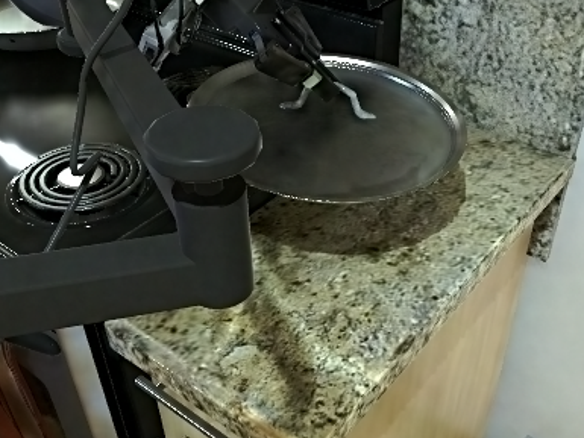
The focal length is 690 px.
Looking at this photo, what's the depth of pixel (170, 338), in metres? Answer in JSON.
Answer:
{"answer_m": 0.716}
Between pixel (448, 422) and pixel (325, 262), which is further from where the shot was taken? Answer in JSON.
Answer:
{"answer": "pixel (448, 422)"}
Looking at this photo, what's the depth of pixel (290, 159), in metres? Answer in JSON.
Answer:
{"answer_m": 0.708}
